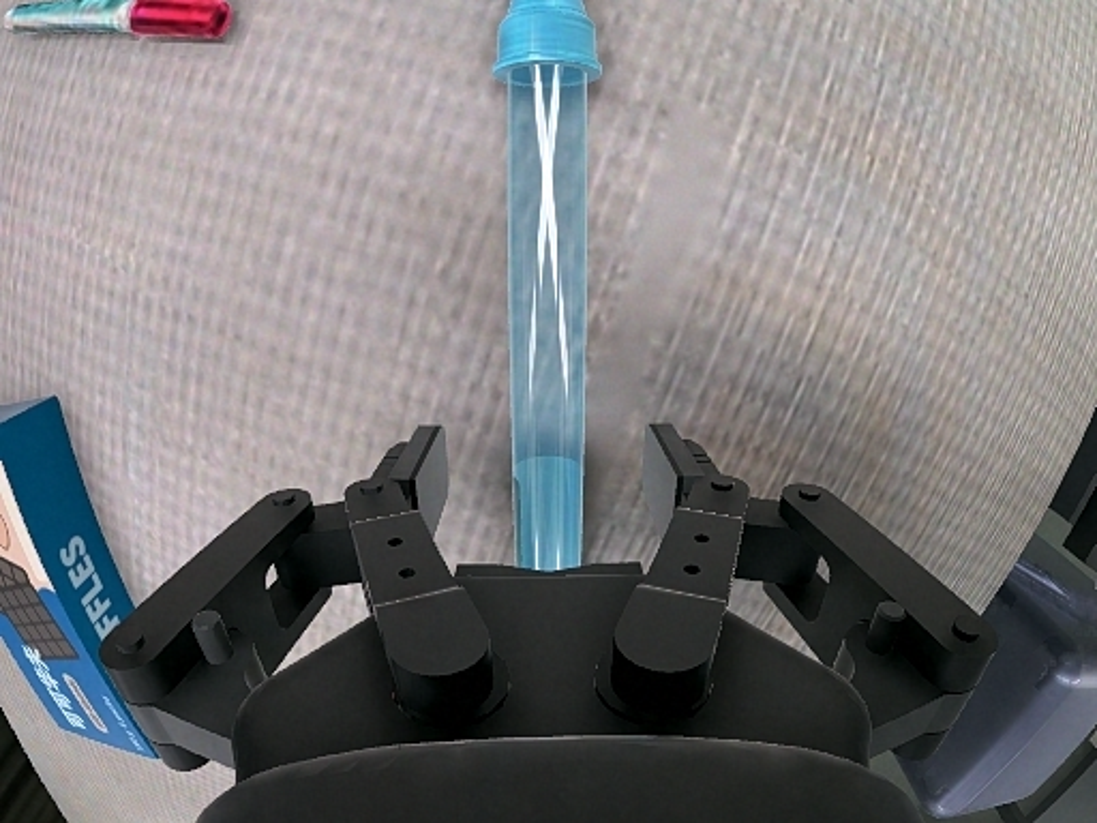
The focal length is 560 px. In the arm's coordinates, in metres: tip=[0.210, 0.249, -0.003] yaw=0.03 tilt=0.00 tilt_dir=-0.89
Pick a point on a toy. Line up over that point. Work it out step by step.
Toy: at (538, 275)
Where the gripper would land: (544, 431)
Offset right in the image ≈ -0.002 m
Offset up in the image ≈ 0.049 m
Image right, in the arm's axes = (cos(yaw), sin(yaw)) = (cos(0.03), sin(0.03)) = (1.000, 0.030)
Image up, in the arm's axes = (-sin(yaw), cos(yaw)) = (-0.030, 1.000)
Move = offset right × image right + offset up × image up = -0.002 × (1.000, 0.030) + 0.049 × (-0.030, 1.000) = (-0.003, 0.049) m
Target = tip + move = (0.210, 0.249) + (-0.003, 0.049) = (0.207, 0.298) m
Length of the move = √((-0.003)² + 0.049²) = 0.049 m
Lined up before moving (within 0.02 m)? 0.049 ≥ 0.02, so no
